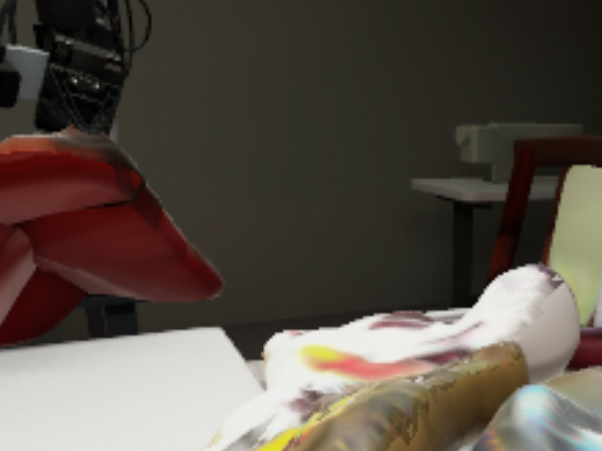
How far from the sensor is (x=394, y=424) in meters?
0.494

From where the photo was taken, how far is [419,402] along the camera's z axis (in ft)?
1.731

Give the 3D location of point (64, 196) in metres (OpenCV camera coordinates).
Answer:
(-0.208, -0.018, 0.777)

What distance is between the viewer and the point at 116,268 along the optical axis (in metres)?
0.932

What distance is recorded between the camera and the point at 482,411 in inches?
23.79

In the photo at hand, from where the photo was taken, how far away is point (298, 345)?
759mm

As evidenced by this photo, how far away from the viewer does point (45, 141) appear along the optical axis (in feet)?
2.380

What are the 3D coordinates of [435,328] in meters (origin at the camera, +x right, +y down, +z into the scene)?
(0.153, 0.117, 0.808)

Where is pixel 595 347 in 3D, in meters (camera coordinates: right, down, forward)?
(0.323, 0.133, 0.751)

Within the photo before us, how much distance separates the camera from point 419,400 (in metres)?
0.530

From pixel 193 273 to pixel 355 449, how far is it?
510 mm

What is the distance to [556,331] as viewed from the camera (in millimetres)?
700

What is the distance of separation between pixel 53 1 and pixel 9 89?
110 mm

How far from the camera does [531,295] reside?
70.7 centimetres
